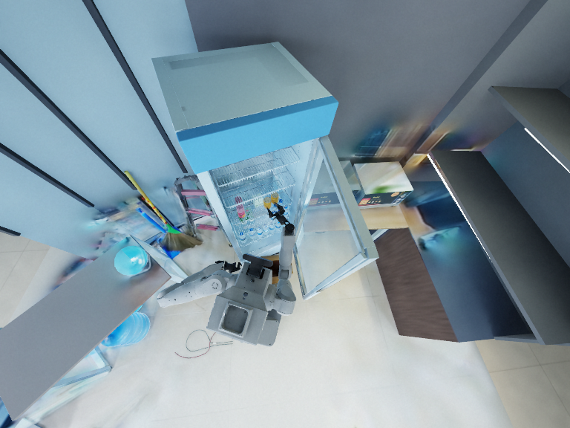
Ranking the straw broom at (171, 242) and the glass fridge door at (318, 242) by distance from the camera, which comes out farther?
The straw broom, I'd say.
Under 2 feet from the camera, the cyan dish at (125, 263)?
no
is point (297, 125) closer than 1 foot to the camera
no
